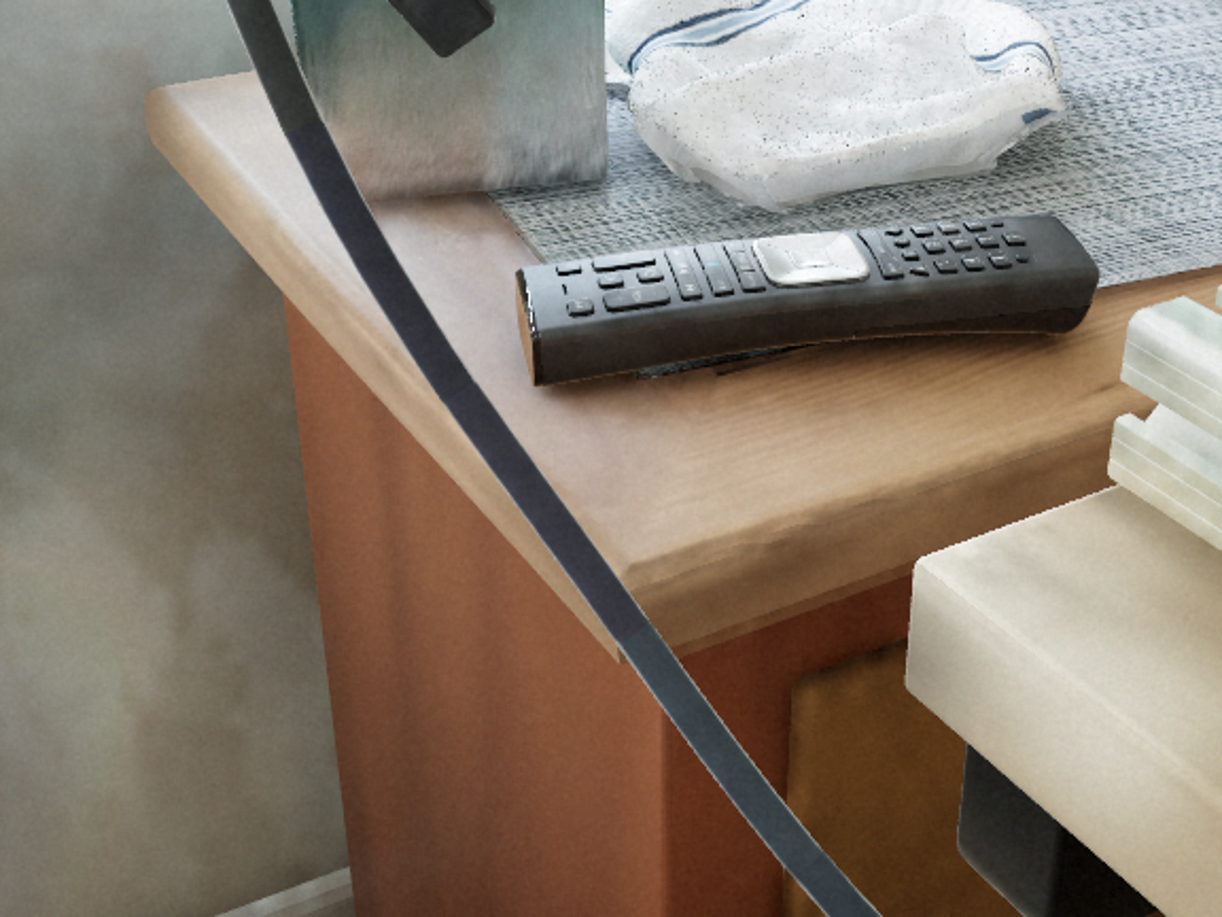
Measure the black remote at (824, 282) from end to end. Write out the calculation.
True span ≈ 18.9 cm
Edge pixels: (518, 328), (1081, 245)
Span in the image = √((1081 - 518)² + (328 - 245)²) = 569 px
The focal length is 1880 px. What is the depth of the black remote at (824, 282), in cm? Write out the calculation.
Depth = focal length · true span / span in the image = 1880 · 18.9 / 569 = 62.4 cm
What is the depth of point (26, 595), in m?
0.979
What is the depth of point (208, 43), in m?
0.895
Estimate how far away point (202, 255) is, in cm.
94.3
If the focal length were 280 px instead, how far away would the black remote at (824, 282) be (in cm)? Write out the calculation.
Depth = focal length · true span / span in the image = 280 · 18.9 / 569 = 9.3 cm
